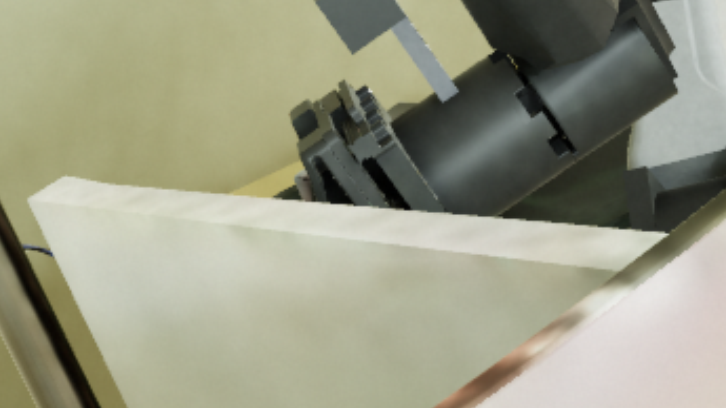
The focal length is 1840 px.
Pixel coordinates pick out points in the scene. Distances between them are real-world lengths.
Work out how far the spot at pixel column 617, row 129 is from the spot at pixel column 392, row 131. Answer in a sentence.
The distance separating the spot at pixel column 617, row 129 and the spot at pixel column 392, row 131 is roughly 9.1 cm.
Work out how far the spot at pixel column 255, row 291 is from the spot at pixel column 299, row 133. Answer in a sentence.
The distance separating the spot at pixel column 255, row 291 and the spot at pixel column 299, row 133 is roughly 13.5 cm.
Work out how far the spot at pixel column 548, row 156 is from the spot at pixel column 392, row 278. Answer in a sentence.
The distance separating the spot at pixel column 548, row 156 and the spot at pixel column 392, row 278 is roughly 17.9 cm.
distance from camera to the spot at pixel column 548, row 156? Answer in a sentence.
From the viewpoint of this photo, the spot at pixel column 548, row 156 is 74.1 cm away.
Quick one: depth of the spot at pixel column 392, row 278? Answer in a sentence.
The range from the camera to the spot at pixel column 392, row 278 is 58.0 cm.
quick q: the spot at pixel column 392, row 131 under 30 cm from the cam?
no
